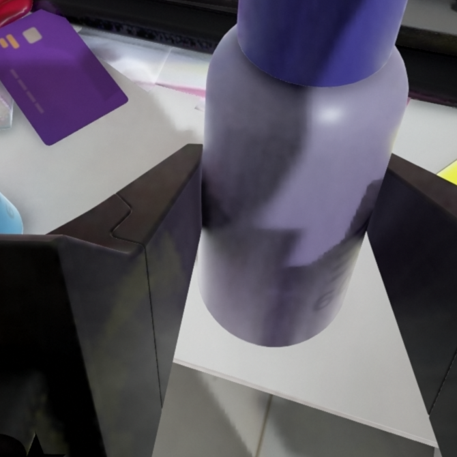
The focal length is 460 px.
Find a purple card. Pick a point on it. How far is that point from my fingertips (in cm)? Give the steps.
Where the fingertips would meet: pixel (274, 166), depth: about 11.2 cm
Purple card: pixel (86, 91), depth: about 26.6 cm
Ahead = object depth - fingertip depth = 26.6 - 11.2 = 15.4 cm
Right of the fingertips: about -9.5 cm
Down from the fingertips: about -5.4 cm
Straight-line distance = sqrt(ahead^2 + right^2 + down^2) = sqrt(15.4^2 + (-9.5)^2 + (-5.4)^2) = 18.9 cm
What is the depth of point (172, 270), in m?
0.079
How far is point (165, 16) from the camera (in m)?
0.279
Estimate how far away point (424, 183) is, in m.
0.085
